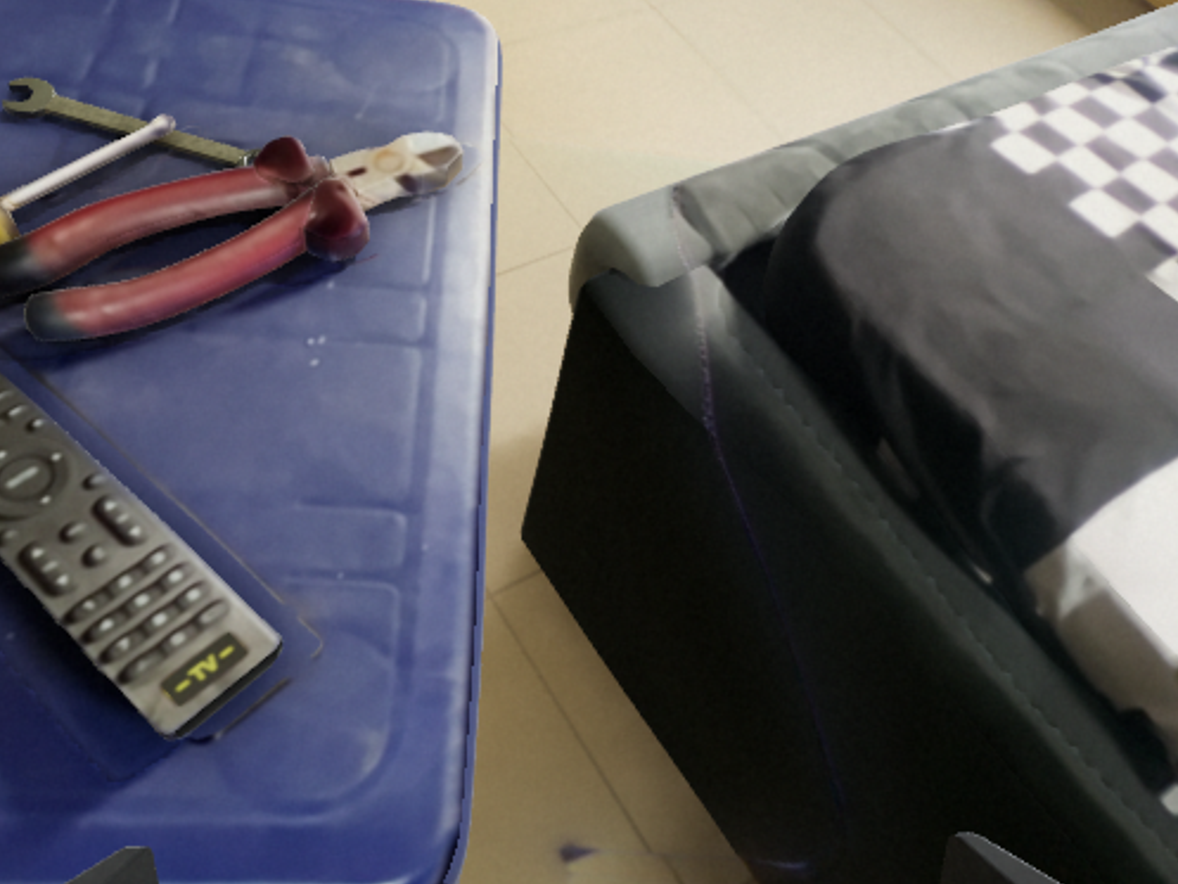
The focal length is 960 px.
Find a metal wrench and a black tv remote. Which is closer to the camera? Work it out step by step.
Metal wrench: pixel (50, 105), depth ≈ 41.0 cm
Black tv remote: pixel (133, 560), depth ≈ 30.0 cm
Depths: 30.0 < 41.0
Answer: black tv remote
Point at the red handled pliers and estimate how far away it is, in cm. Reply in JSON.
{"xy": [292, 181], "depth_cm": 38.9}
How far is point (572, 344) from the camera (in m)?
0.761
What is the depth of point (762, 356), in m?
0.695
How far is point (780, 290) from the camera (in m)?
0.691
